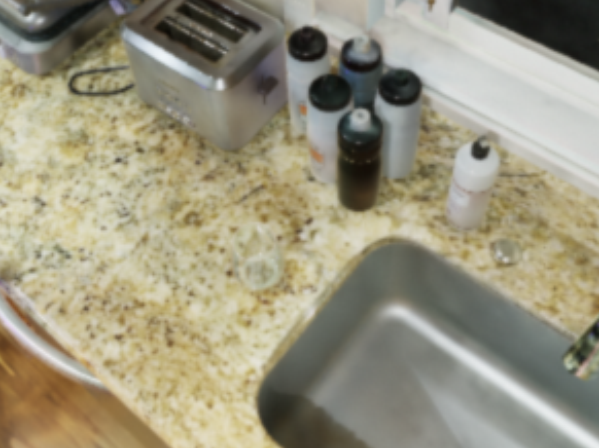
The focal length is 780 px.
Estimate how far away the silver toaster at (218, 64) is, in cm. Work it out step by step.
True size ~ 31.7 cm
Opposite edges: (132, 12), (283, 105)
Size in pixels = sqrt((283 - 132)**2 + (105 - 12)**2) = 177 px
Depth = focal length * true size / size in pixels = 780 * 31.7 / 177 = 139.7 cm
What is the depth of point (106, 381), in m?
1.172
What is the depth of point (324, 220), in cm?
130.6
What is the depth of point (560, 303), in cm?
118.0
